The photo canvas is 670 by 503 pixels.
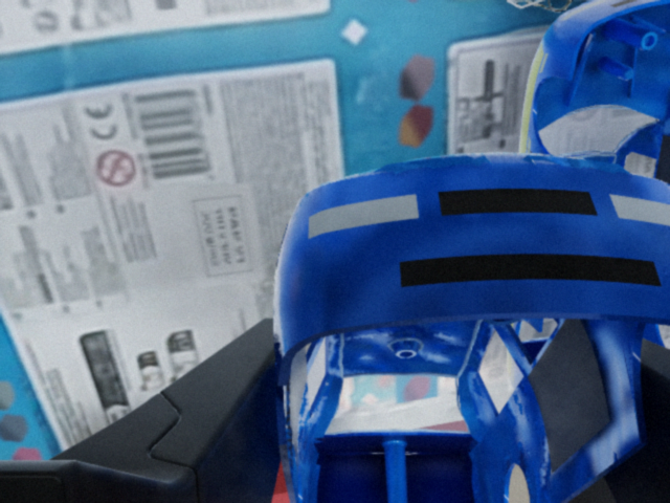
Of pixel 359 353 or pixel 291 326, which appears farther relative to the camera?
pixel 359 353

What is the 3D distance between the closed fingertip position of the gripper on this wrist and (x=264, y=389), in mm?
35

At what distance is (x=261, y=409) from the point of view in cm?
8.5

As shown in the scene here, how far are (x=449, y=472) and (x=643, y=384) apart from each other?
0.301 feet

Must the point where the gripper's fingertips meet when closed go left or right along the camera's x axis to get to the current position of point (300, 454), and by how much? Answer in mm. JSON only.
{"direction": "left", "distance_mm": 22}

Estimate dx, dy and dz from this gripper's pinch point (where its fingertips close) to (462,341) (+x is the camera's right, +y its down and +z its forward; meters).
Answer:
(0.014, 0.003, 0.028)

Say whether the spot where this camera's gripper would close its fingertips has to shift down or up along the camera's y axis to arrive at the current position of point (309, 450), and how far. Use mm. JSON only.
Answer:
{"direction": "down", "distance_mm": 32}

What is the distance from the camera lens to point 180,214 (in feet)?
0.638

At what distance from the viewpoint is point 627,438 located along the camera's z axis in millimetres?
86

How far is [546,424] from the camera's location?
0.117 m

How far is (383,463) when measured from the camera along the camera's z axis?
17.0 cm

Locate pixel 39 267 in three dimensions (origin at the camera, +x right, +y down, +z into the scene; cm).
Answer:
(-8.8, 0.5, 19.2)

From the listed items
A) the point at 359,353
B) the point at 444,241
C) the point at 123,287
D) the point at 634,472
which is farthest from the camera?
the point at 123,287

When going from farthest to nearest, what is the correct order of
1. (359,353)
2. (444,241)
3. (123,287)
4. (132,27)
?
(123,287), (132,27), (359,353), (444,241)

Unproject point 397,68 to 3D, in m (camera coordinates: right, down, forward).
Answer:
(0.017, -0.051, 0.180)

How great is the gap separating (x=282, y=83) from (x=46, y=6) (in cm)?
6.2

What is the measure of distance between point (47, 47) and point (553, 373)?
0.470 ft

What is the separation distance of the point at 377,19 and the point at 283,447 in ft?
0.417

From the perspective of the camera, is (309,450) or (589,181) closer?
(589,181)

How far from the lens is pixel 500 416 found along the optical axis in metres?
0.144

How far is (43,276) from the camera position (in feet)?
0.635

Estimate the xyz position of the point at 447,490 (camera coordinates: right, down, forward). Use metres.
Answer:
(0.029, 0.062, 0.166)

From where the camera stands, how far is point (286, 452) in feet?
0.276

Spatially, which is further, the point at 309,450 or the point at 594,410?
the point at 309,450

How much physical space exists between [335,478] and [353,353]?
0.138ft

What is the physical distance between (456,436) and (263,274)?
81 mm

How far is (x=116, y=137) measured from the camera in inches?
7.09
